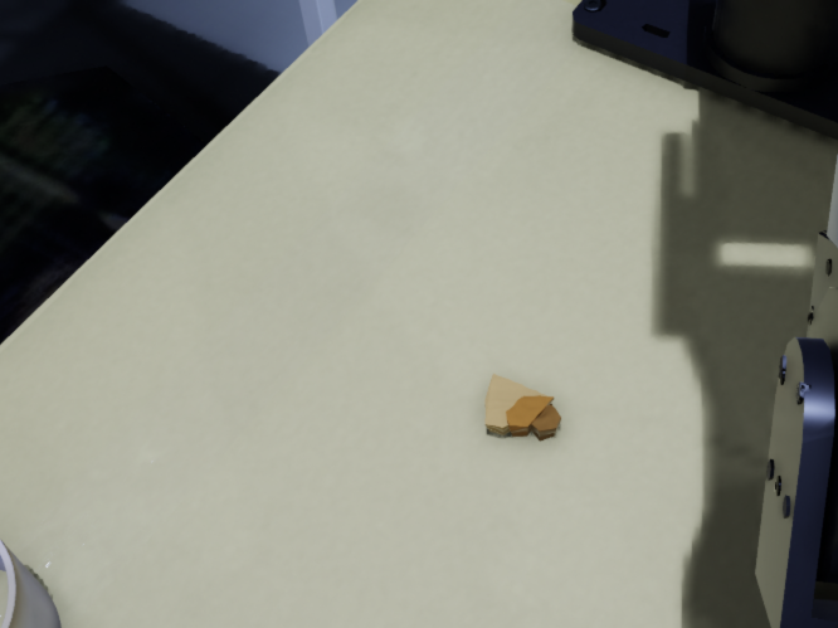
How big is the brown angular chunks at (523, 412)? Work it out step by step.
Physical size ≈ 3.3 cm
Opposite edges: (484, 400), (558, 424)
Size in pixels = √((558 - 484)² + (424 - 400)²) = 78 px
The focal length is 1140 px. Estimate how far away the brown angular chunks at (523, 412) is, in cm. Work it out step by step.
Depth = focal length × physical size / size in pixels = 1140 × 3.3 / 78 = 48.2 cm
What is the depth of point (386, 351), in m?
0.502
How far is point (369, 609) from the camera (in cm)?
43.6
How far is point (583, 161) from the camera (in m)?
0.555
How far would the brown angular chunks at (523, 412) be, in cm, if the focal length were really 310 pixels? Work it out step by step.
Depth = focal length × physical size / size in pixels = 310 × 3.3 / 78 = 13.1 cm
